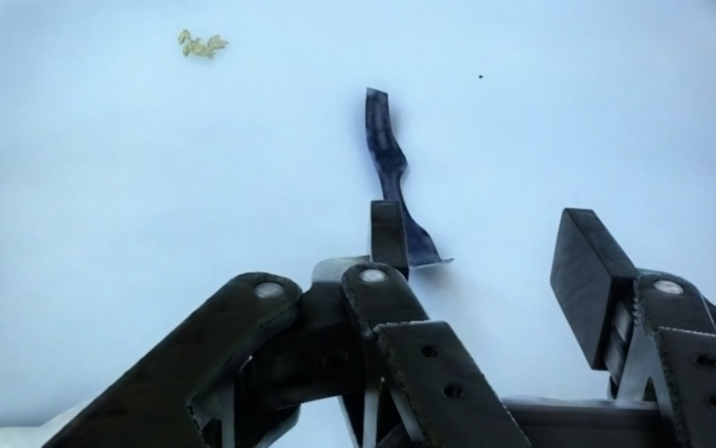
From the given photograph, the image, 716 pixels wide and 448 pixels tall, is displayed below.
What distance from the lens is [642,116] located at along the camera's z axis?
291 mm

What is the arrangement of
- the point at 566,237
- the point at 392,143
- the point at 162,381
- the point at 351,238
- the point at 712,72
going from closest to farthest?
1. the point at 162,381
2. the point at 566,237
3. the point at 351,238
4. the point at 392,143
5. the point at 712,72

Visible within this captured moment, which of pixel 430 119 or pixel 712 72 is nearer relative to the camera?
pixel 430 119

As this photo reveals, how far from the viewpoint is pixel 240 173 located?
0.862 feet

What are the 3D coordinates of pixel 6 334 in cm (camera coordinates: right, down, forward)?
(-11.0, 3.5, 21.9)

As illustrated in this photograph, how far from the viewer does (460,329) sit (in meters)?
0.226

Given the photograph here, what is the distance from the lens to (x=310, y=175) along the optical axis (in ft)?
0.865

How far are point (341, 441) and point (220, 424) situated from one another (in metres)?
0.107

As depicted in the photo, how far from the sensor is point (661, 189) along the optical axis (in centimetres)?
26.7

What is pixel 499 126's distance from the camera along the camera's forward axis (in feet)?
0.930

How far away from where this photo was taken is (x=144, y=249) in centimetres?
24.0

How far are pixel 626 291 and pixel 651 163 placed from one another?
15.8 centimetres

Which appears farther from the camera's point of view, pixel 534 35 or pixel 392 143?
pixel 534 35

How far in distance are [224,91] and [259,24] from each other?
1.82 inches

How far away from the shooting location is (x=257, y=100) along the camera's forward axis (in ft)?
0.941

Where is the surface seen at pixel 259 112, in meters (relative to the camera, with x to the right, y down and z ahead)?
(-0.040, -0.045, 0.283)

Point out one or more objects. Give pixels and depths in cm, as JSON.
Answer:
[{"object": "dark wavy strip", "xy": [378, 125], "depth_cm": 27.4}]

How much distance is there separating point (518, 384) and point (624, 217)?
8.2 centimetres
